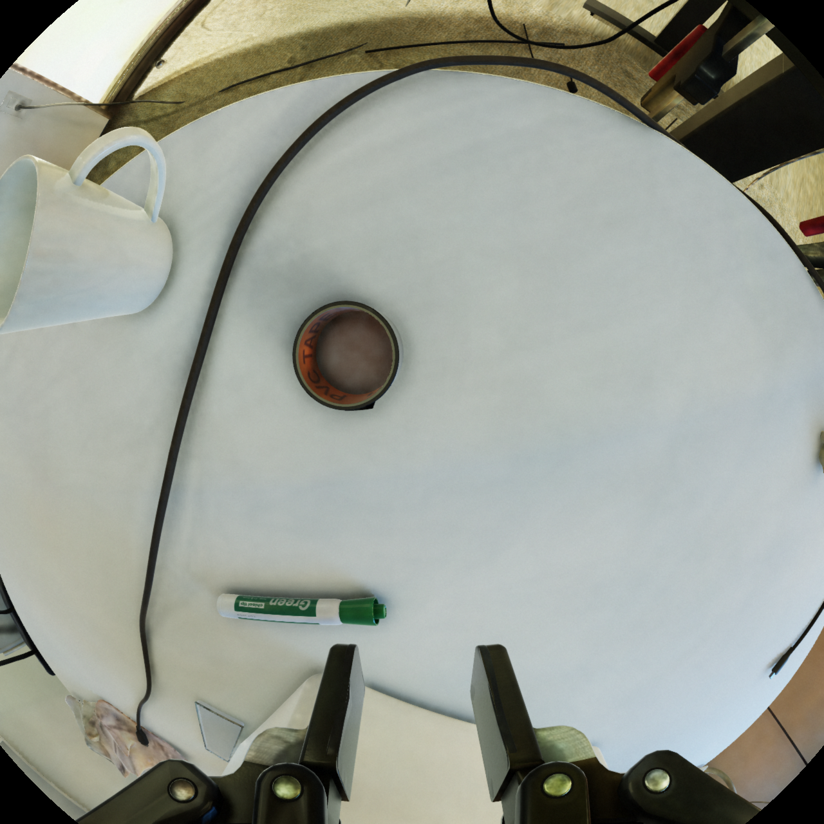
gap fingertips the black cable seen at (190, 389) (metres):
0.180
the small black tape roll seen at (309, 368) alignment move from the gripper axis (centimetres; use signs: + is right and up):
[-5.0, 7.3]
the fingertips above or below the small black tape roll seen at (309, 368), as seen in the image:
below
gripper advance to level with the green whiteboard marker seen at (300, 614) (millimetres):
106
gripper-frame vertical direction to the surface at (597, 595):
down
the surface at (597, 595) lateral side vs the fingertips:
right
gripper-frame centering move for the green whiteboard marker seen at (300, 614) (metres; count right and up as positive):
[-0.072, -0.079]
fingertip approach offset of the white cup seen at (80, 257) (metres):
0.040
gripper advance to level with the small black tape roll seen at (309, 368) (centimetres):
10.2
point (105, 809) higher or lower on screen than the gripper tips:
lower
